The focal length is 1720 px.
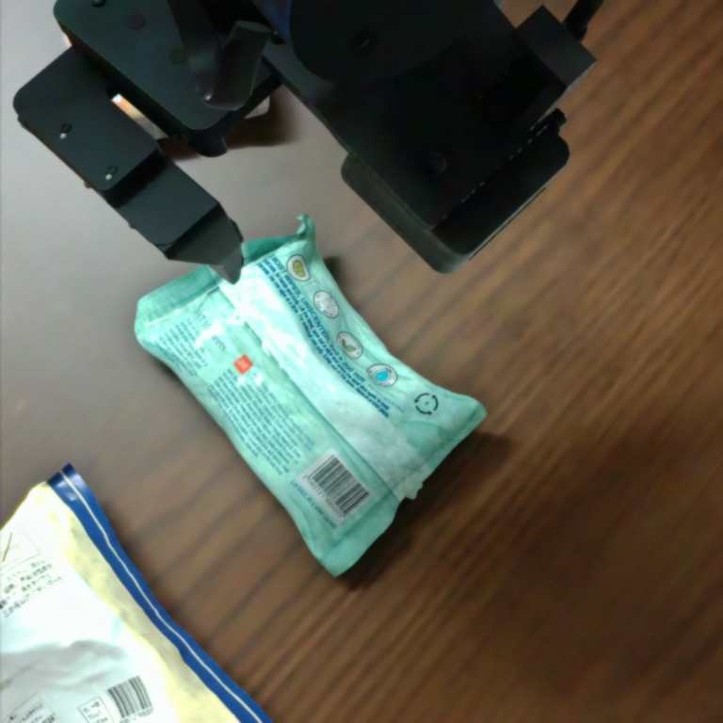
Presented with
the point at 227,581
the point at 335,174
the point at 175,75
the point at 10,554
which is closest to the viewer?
the point at 175,75

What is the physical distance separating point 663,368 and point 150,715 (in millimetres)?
242

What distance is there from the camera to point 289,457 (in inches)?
24.83

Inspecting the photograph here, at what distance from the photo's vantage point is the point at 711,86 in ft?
2.323

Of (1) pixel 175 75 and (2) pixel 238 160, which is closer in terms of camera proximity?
(1) pixel 175 75

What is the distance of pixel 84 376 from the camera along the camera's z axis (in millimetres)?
661

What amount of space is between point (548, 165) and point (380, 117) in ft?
0.146

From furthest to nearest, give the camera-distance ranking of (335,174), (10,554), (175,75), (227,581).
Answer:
(335,174) > (227,581) > (10,554) > (175,75)

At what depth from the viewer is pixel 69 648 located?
587mm

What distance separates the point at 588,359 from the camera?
2.218ft

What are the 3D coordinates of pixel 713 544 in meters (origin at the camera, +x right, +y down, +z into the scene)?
(0.135, 0.070, 0.661)

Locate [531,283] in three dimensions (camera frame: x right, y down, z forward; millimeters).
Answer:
(67, -31, 682)

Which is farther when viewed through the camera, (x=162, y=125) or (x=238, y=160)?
(x=238, y=160)

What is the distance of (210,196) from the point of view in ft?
1.493

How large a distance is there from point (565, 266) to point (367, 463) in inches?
4.80

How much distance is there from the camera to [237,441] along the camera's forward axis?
635 mm

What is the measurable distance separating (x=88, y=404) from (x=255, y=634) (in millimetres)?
109

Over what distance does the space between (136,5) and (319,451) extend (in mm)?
221

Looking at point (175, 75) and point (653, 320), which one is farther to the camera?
point (653, 320)

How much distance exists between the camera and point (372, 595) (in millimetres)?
648

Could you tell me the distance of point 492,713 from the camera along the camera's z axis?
0.640m

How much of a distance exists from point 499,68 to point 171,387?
279 mm

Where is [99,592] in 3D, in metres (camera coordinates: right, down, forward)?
(-0.091, 0.080, 0.597)
